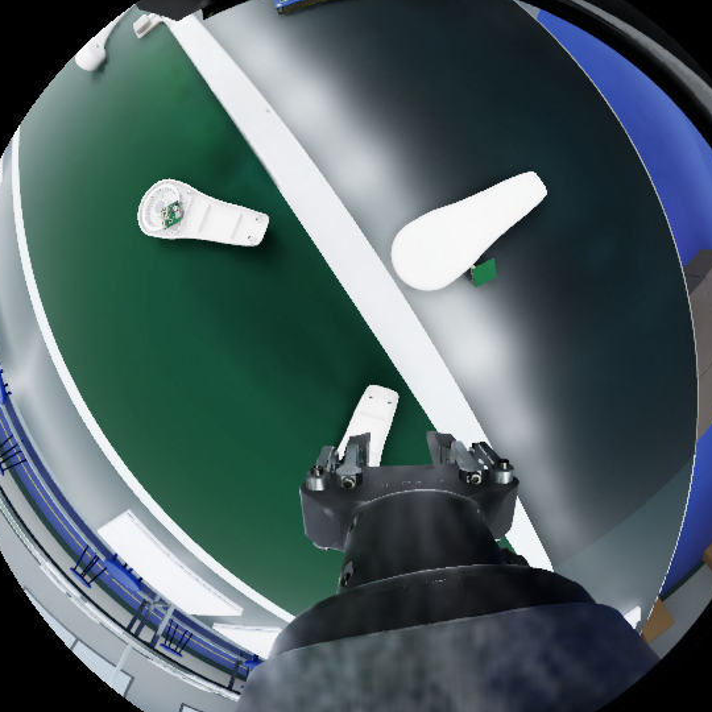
### Taking depth into account, what's the distance between the spot at pixel [558, 322] and the white housing shell near [430, 239]?
~160 mm

### Camera-to-spot at pixel [530, 443] range?
Maybe 288 mm.

### How much farther from the viewer is the spot at pixel [700, 408] than the white housing shell near [430, 239]?
Looks like 532 mm.

### How far is the spot at pixel [596, 114] from where the picture was taken?
The spot at pixel [596, 114] sits about 177 mm away.

### does the spot at pixel [394, 118] exceed 500 mm in distance from the camera
Write 1 for yes and 0 for no.
0

### For this image, determine the depth of the spot at pixel [532, 290].
Close to 246 mm.

### I'd like to know the distance between the spot at pixel [394, 118] and the spot at pixel [596, 114].
roughly 252 mm

